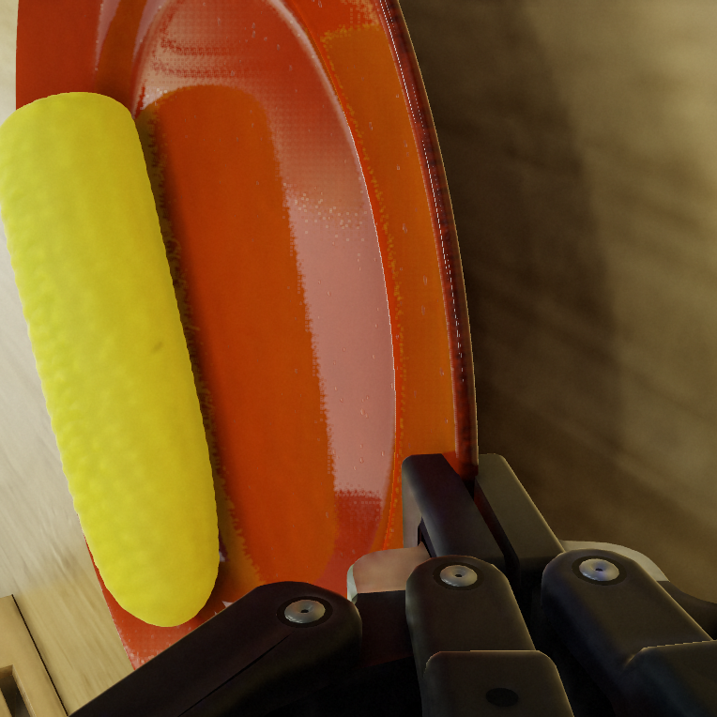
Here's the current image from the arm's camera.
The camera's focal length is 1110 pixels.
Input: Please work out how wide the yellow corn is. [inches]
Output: Around 1.6 in, I'd say.
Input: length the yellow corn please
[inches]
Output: around 5.7 in
